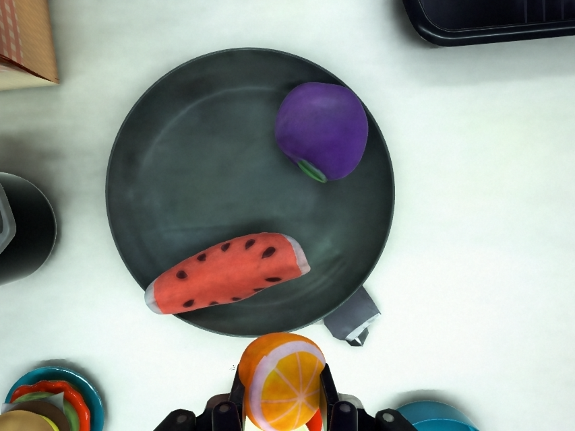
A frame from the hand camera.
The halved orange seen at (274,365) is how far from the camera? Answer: Looks like 0.152 metres.
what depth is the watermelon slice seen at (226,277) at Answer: It's 0.221 metres away.
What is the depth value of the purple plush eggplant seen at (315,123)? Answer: 0.202 metres or so.
